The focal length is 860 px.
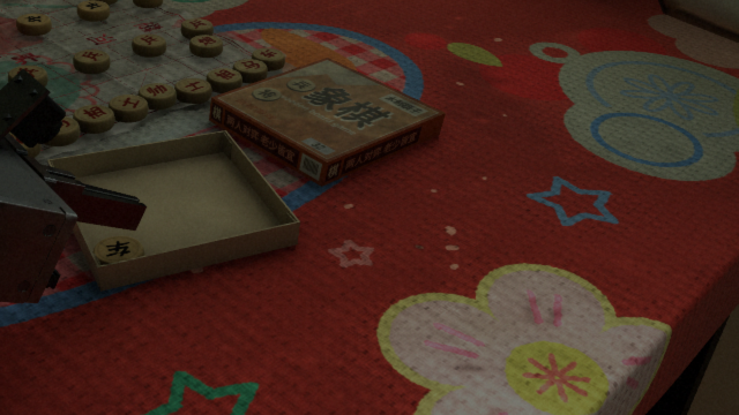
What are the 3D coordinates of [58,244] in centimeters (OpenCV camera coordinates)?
(-13.0, 1.6, 36.0)

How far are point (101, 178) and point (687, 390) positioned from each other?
0.811 m

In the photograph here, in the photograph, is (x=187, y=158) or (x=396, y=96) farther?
(x=396, y=96)

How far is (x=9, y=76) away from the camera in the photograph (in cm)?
65.2

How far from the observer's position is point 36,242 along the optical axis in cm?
35.2

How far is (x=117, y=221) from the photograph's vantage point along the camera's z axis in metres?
0.463

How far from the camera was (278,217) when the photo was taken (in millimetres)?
546

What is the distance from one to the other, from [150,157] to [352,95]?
168 millimetres

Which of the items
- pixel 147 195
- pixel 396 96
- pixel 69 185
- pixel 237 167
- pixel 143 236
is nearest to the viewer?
pixel 69 185

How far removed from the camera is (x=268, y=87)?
2.190 ft

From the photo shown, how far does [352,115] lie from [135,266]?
22.4cm

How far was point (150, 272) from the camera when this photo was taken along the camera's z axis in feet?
1.595

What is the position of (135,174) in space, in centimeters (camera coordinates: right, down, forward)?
(-15.6, -2.2, 57.6)

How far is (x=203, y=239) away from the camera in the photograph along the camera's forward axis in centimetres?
52.4

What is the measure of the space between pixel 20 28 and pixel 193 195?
0.292m

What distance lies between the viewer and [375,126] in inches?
24.84

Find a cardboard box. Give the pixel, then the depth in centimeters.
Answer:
(288,118), 62.8 centimeters

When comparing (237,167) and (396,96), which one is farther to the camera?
(396,96)
